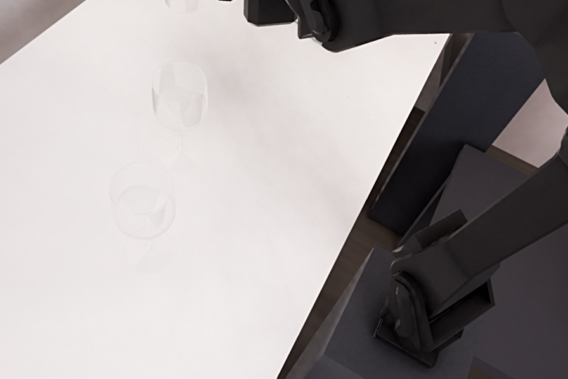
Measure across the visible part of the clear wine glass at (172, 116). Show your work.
Actual size ~ 5.2 cm
Endpoints: (154, 116), (205, 116)
Size in pixels = 205 - 154 = 51 px
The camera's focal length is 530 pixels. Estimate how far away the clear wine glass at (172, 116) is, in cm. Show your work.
Depth = focal length * actual size / size in pixels = 530 * 5.2 / 51 = 54.0 cm
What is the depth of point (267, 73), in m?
0.729
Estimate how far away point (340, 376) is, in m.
0.552
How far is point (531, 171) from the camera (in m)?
1.650
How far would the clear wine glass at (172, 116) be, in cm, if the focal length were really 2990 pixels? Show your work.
Depth = focal length * actual size / size in pixels = 2990 * 5.2 / 51 = 304.9 cm
